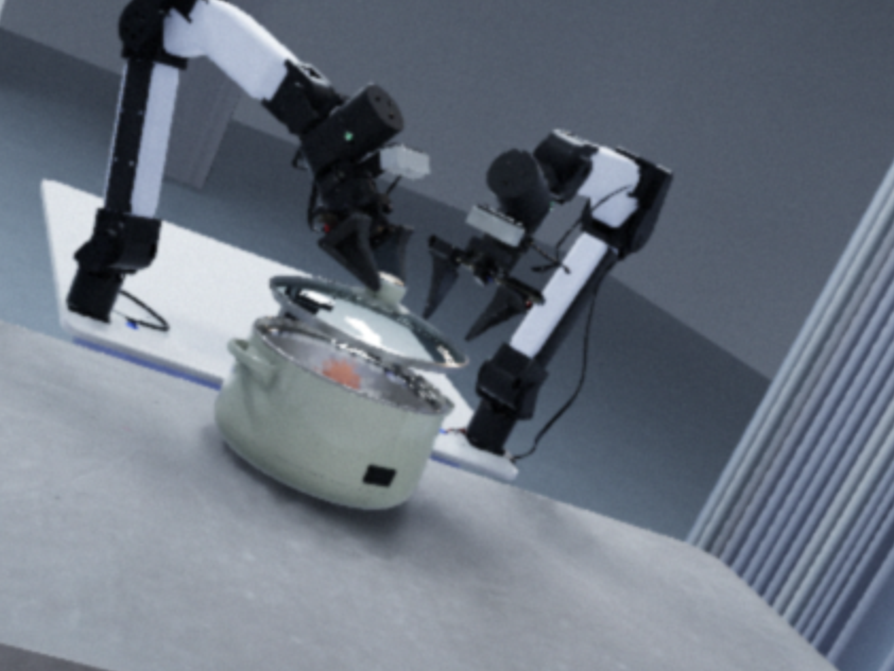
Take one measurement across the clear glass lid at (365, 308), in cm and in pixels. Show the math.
Actual size ≈ 20.5 cm
Opposite edges: (284, 276), (456, 345)
Size in the image = √((456 − 284)² + (345 − 276)²) = 185 px
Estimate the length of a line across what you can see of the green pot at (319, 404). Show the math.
Actual size ≈ 23.9 cm
Opposite edges: (227, 374), (427, 460)
Size in the image = √((427 − 227)² + (460 − 374)²) = 218 px
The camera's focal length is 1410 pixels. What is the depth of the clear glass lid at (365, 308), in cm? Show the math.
Depth = focal length × actual size / size in the image = 1410 × 20.5 / 185 = 156.2 cm
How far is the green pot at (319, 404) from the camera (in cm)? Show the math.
Depth = focal length × actual size / size in the image = 1410 × 23.9 / 218 = 154.6 cm
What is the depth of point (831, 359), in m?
3.027
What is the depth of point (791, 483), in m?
3.055
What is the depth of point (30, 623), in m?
1.022
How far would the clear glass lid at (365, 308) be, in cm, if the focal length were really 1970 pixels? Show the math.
Depth = focal length × actual size / size in the image = 1970 × 20.5 / 185 = 218.3 cm
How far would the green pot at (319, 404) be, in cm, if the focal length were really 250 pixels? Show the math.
Depth = focal length × actual size / size in the image = 250 × 23.9 / 218 = 27.4 cm
